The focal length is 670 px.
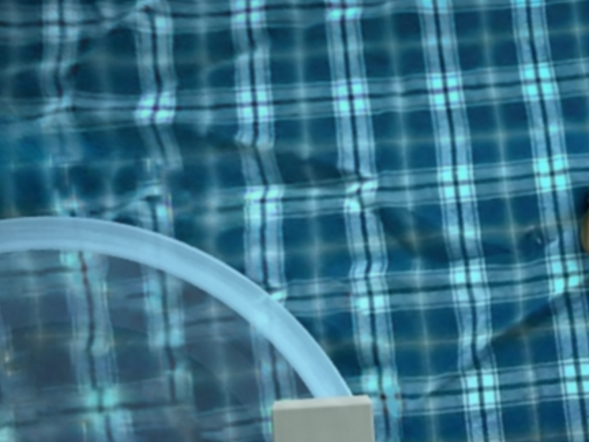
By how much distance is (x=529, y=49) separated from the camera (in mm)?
269

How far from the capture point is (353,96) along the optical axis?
0.870 ft

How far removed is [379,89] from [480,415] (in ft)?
0.43

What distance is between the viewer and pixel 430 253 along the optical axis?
0.26 meters

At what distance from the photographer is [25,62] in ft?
0.86

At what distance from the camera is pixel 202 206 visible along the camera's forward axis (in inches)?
10.16

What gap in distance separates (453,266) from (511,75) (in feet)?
0.27

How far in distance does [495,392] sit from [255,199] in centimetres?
11.6

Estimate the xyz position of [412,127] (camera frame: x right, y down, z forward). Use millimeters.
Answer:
(47, -37, 263)

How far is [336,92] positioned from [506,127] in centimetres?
6.9

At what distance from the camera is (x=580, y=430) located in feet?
0.82

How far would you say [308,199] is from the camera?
25.9cm

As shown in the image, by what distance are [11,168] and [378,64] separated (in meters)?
0.15

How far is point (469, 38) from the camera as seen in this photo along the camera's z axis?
0.27 metres

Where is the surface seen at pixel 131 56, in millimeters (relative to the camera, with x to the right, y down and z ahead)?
(-64, -65, 265)

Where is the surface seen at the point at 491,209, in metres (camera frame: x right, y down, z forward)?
(0.077, -0.005, 0.259)

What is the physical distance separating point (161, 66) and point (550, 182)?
0.16 meters

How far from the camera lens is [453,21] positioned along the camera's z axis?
0.27 meters
